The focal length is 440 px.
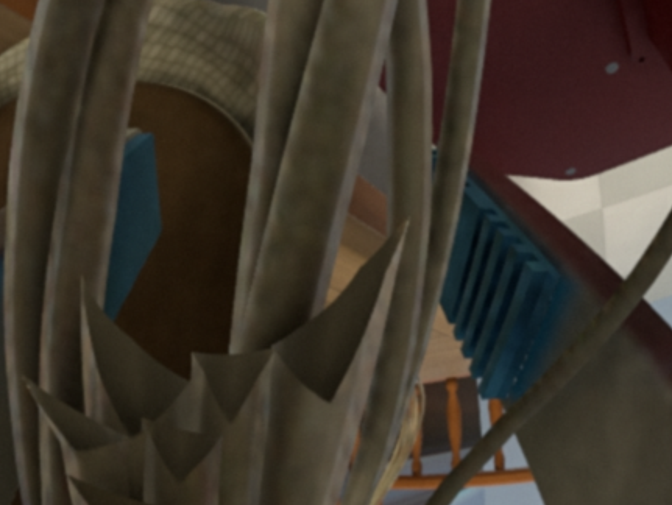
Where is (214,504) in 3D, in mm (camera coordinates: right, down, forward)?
(-5, 11, 16)

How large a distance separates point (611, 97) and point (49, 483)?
438 mm

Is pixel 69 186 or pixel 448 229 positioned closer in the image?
pixel 69 186

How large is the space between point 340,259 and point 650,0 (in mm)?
327

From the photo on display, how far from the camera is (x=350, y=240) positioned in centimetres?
38.2

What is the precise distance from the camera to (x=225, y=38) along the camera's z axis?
14.0 cm

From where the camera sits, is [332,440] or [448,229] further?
[448,229]

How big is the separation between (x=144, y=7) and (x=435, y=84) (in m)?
0.339

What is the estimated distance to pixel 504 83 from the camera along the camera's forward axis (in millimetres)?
321

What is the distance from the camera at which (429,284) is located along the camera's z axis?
0.043 m

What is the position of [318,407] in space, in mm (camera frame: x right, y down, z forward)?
(-1, 6, 17)

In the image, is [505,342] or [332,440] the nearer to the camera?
[332,440]

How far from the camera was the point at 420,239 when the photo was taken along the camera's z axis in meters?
0.036

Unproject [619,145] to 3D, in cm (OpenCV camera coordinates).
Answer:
(30.6, -11.0, 39.0)

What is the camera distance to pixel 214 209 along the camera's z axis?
0.499 ft

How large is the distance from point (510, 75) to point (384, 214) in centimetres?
21.6

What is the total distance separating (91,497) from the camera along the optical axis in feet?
0.042

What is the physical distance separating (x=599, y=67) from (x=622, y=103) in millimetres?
63

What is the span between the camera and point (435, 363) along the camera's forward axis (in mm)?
903

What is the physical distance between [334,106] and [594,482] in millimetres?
40

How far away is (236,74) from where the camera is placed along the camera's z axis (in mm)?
154
